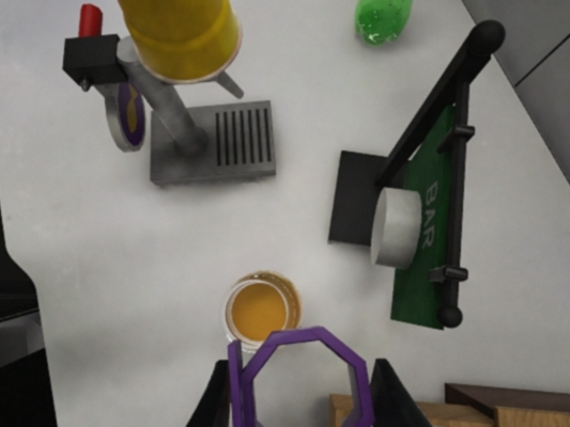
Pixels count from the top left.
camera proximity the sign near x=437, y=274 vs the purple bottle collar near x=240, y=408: The purple bottle collar
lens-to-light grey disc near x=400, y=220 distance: 21.7 centimeters
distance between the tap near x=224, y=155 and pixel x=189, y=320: 17.6 centimeters
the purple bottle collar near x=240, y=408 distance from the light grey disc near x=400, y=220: 15.1 centimeters
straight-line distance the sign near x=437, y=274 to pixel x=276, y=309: 9.9 centimeters
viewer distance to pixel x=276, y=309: 21.7 centimeters
